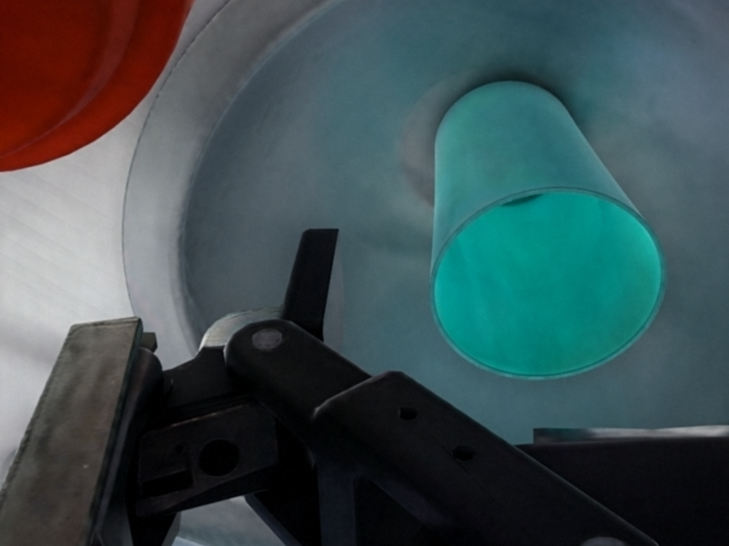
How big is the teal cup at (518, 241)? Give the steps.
Real span ≈ 7.1 cm
Edge pixels: (438, 130), (605, 362)
Span in the image = sqrt((605 - 438)^2 + (362 - 130)^2) = 286 px
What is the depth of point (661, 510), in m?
0.09
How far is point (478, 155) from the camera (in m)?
0.18
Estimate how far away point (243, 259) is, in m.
0.20
